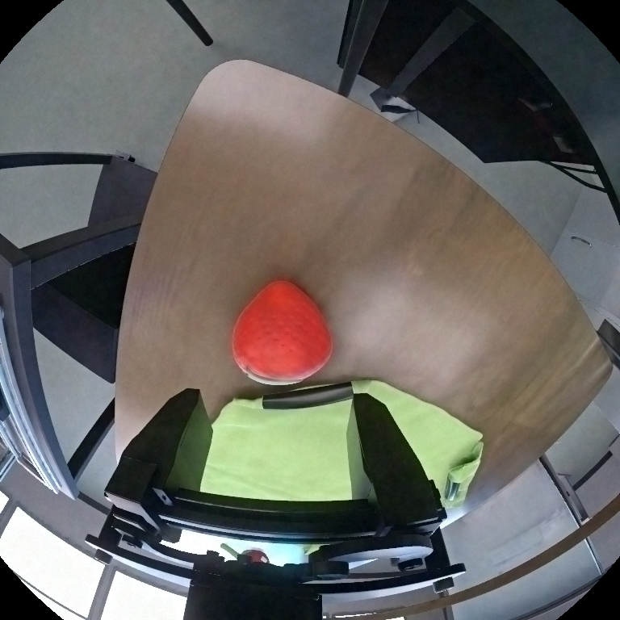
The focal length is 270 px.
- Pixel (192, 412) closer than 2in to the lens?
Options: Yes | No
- No
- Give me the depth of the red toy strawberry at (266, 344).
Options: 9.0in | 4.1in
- 4.1in
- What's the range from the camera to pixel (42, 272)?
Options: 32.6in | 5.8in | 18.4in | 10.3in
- 5.8in
